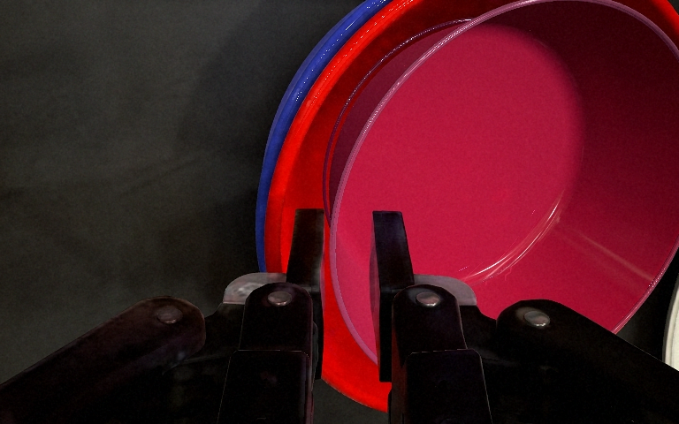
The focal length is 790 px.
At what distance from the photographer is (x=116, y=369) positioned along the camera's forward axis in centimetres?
12.1

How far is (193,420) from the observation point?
136 mm

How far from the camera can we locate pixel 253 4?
0.734 feet

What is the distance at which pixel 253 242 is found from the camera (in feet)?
0.830

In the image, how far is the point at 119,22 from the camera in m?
0.212

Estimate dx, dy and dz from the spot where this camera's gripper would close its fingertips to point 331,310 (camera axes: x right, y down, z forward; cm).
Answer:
(-0.5, 2.2, 6.0)

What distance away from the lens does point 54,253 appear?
22.9 centimetres

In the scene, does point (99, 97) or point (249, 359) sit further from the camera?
point (99, 97)

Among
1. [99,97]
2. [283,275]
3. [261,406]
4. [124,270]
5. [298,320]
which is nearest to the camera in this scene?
[261,406]

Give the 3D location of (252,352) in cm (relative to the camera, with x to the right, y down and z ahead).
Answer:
(-1.3, 2.1, 11.6)

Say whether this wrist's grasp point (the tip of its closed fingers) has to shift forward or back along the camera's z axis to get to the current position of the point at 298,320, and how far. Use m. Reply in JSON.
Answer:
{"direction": "back", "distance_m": 0.053}

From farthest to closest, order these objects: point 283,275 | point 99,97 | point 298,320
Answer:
1. point 99,97
2. point 283,275
3. point 298,320

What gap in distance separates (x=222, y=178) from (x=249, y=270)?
0.111ft

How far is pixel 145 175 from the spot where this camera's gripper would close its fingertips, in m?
0.077

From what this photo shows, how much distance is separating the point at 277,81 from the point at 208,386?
12.2 centimetres

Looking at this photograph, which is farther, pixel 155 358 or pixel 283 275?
pixel 283 275

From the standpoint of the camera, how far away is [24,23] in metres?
0.203

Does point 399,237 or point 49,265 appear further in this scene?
point 49,265

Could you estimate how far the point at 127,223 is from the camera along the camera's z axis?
23.4 cm

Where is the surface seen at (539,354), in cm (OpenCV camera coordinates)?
(3.2, 2.3, 12.7)

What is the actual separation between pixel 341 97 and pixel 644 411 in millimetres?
145

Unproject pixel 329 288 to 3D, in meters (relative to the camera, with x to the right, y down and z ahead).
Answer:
(-0.003, 0.024, 0.249)

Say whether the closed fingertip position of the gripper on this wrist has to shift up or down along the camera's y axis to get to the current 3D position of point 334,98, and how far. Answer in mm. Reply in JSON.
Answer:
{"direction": "up", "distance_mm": 42}

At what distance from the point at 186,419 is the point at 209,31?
12.3 cm

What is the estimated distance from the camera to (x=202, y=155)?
0.772ft

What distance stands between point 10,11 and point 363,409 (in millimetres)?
184
